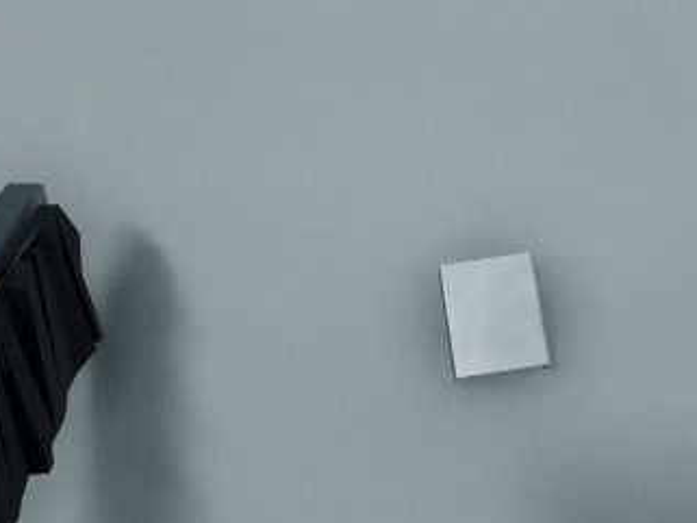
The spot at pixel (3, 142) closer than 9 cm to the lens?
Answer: no
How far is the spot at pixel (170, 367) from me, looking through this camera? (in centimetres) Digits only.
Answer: 13.7
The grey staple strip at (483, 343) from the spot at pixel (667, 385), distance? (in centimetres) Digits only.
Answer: 2.5
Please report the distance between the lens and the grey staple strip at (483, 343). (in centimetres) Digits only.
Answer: 12.8
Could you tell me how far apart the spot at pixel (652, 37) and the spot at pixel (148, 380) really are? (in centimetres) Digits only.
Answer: 8.2
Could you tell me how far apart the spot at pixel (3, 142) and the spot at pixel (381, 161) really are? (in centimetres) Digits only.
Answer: 5.2
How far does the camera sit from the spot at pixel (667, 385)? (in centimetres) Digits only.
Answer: 13.0
